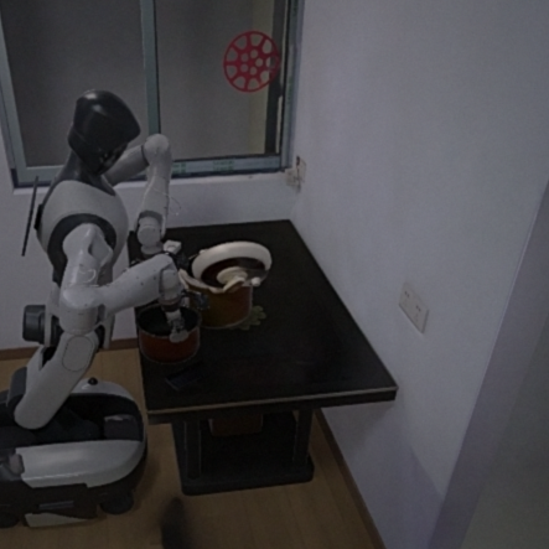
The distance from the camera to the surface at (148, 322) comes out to 230 cm.
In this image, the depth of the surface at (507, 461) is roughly 189 cm.
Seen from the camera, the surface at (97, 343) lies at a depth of 220 cm.
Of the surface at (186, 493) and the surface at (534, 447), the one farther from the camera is the surface at (186, 493).
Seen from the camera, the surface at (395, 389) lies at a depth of 218 cm.
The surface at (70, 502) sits 229 cm from the camera.
